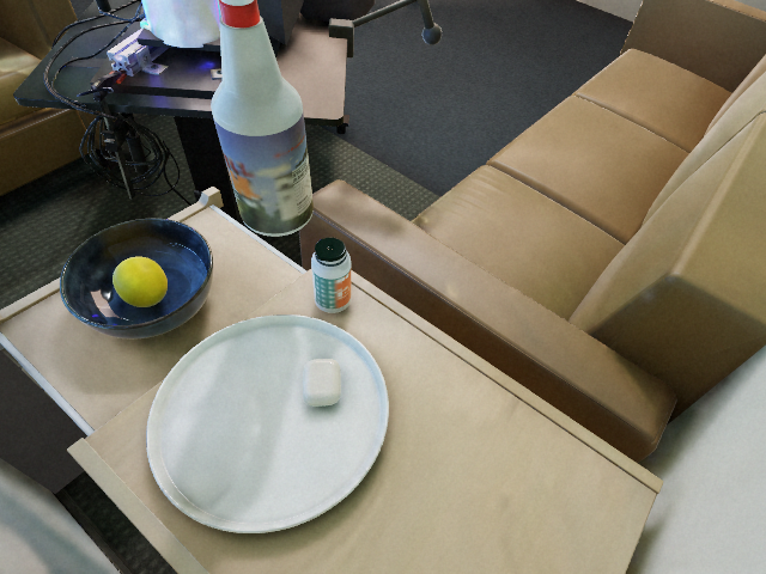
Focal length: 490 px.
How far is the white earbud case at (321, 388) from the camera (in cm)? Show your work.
Physical size ≈ 5.8 cm
Endpoints: (321, 358), (321, 406)
Apparent size = 406 − 358 = 48 px
Distance from the camera = focal length × physical size ÷ apparent size = 490 × 5.8 ÷ 48 = 59.2 cm
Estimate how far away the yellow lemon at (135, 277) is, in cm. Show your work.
Physical size ≈ 7.1 cm
Endpoints: (120, 262), (159, 301)
Apparent size = √((159 − 120)² + (301 − 262)²) = 55 px
Distance from the camera = focal length × physical size ÷ apparent size = 490 × 7.1 ÷ 55 = 63.3 cm
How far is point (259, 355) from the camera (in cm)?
61.4
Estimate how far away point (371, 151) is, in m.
2.16
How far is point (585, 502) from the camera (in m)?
0.55
